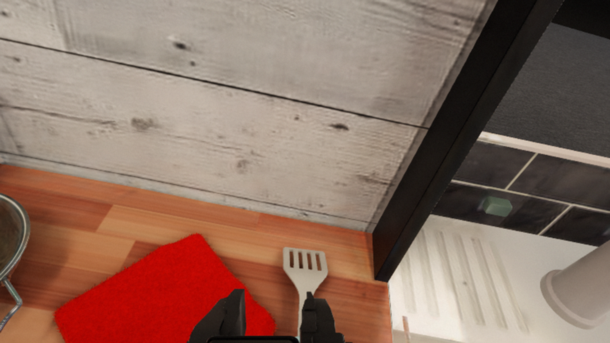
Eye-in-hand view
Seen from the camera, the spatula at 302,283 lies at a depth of ten inches.
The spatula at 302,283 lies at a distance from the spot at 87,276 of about six inches.
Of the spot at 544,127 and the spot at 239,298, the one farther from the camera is the spot at 544,127.
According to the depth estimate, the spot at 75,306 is eight inches from the camera.
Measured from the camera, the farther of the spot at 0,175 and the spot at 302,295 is the spot at 0,175.
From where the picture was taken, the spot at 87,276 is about nine inches away.
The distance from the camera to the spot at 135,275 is nine inches.
